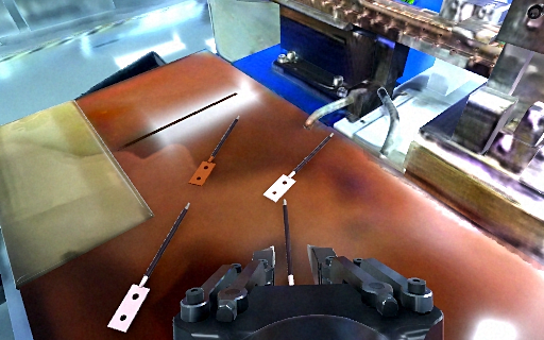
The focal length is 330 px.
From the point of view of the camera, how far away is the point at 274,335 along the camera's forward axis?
8.3 cm

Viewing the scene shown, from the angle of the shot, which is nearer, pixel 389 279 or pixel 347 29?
pixel 389 279

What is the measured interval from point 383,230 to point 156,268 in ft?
0.571

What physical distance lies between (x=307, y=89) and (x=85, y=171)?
0.256 meters

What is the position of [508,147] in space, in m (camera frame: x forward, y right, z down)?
(0.229, 0.164, -0.016)

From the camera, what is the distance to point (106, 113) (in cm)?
38.7

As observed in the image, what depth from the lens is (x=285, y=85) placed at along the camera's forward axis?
40.9 cm

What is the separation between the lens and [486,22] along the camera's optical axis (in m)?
0.270

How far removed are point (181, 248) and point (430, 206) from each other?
0.204m

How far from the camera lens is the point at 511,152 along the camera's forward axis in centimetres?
22.9

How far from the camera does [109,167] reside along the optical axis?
31.4cm

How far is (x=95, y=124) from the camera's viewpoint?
37.1 centimetres

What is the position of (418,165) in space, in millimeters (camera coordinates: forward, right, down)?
(277, 123, -4)

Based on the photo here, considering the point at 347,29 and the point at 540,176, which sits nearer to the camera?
the point at 540,176

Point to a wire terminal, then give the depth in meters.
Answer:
(130, 309), 0.219 meters

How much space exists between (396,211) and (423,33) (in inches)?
6.34

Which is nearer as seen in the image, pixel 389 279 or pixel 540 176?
pixel 389 279

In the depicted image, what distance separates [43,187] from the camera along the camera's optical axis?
0.299 m
